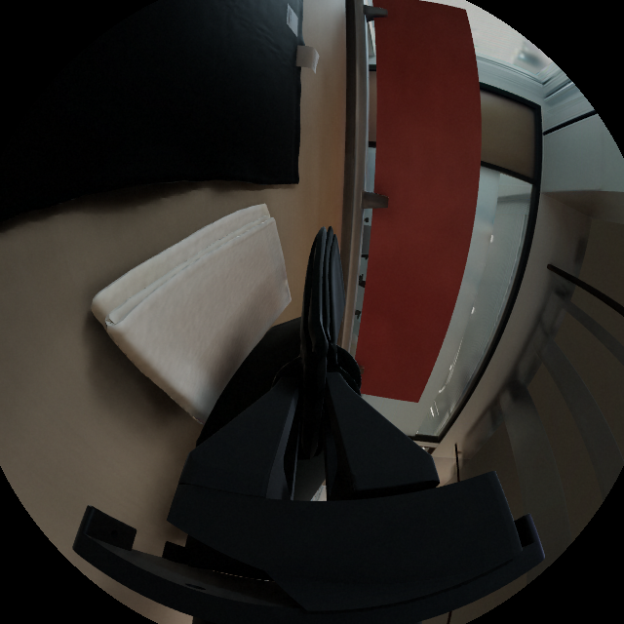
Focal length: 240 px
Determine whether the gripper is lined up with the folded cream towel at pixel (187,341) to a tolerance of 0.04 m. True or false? false
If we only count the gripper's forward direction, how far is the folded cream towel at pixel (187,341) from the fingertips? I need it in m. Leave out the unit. 0.011
